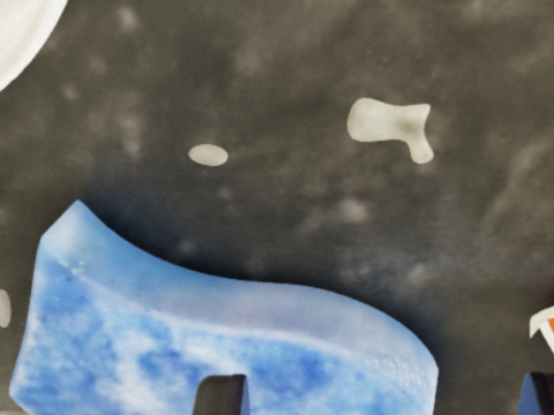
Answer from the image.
Prompt: distance camera the spot at pixel (264,166)
(in centimetres)
Response: 18.3 centimeters

Prompt: Taking depth into account, what's the distance between the spot at pixel (289,285) and the spot at pixel (171,141) (centimetres)?
Response: 5.0 centimeters

Prompt: what depth is the spot at pixel (109,22) at
(in centimetres)
Response: 17.4 centimeters

